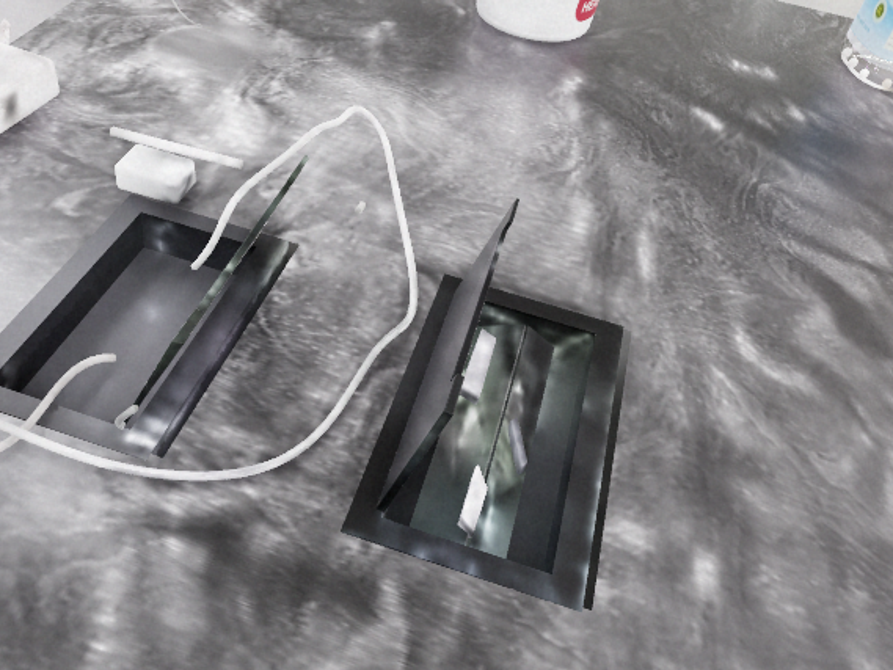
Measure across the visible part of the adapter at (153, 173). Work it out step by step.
True span ~ 5.5 cm
Opposite edges: (118, 163), (192, 184)
Span in pixels = sqrt((192 - 118)**2 + (184 - 163)**2) = 77 px
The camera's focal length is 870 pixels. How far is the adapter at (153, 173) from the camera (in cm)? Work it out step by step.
Depth = focal length * true span / span in pixels = 870 * 5.5 / 77 = 62.1 cm
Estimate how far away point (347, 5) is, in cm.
92.5
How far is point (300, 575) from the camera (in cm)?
43.8
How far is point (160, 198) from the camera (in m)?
0.64
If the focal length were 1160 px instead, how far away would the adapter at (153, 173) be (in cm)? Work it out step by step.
Depth = focal length * true span / span in pixels = 1160 * 5.5 / 77 = 82.9 cm
